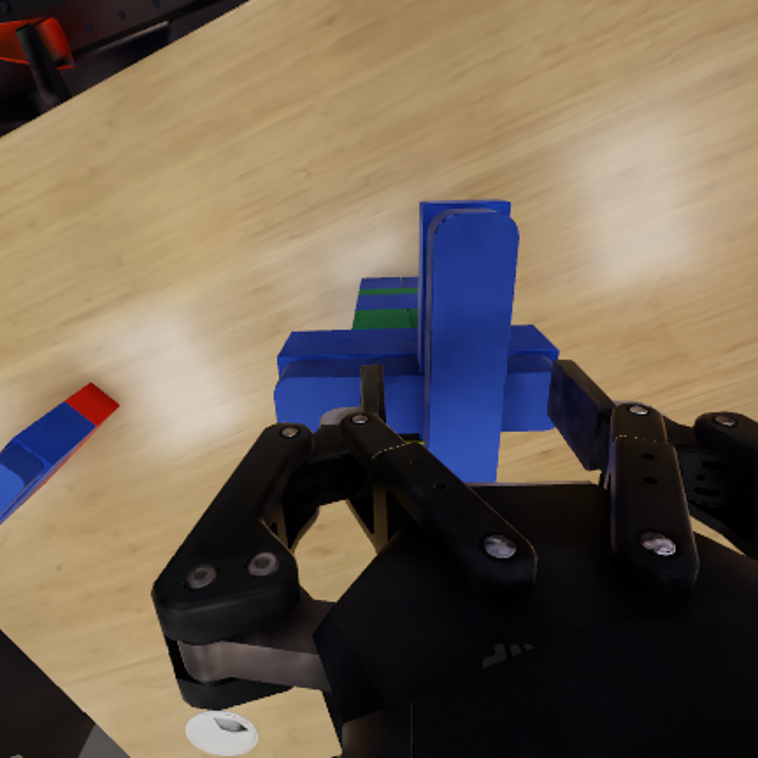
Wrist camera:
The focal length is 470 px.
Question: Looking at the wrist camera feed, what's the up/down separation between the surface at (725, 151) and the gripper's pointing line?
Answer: Shift 83 millimetres up to line up.

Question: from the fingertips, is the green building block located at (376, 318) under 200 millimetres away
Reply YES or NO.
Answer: YES.

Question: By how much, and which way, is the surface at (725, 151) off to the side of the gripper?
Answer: Around 209 millimetres to the right.

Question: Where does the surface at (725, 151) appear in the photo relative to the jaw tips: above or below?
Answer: The surface at (725, 151) appears above the jaw tips in the photo.

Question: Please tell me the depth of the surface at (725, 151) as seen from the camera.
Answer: About 326 millimetres.

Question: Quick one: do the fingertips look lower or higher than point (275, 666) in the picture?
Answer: In the picture, the fingertips appear higher than point (275, 666).

